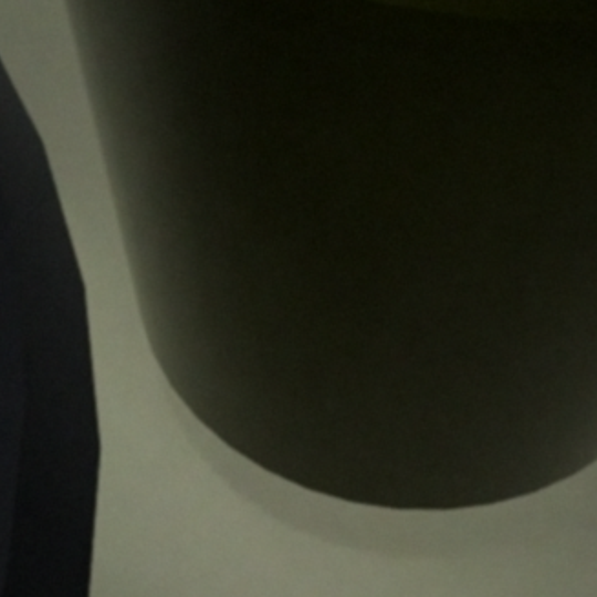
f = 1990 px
1. Could you tell me how far apart the spot at (10, 495) and the spot at (444, 470) really are (cm)?
41.0 centimeters
2. Could you tell me how far apart the spot at (214, 338) and the spot at (444, 278) really are (cm)?
11.7 centimeters
3. Could you tell me how far apart the spot at (380, 444) and the spot at (287, 39) really are (cm)?
21.7 centimeters
4. distance from camera to the spot at (424, 196) (cm)?
54.5 centimeters
5. In terms of distance to the camera, which is greater: the spot at (287, 39) or the spot at (380, 444)?
The spot at (380, 444)
6. What depth does the camera see the spot at (444, 278) at (cm)?
58.1 centimeters
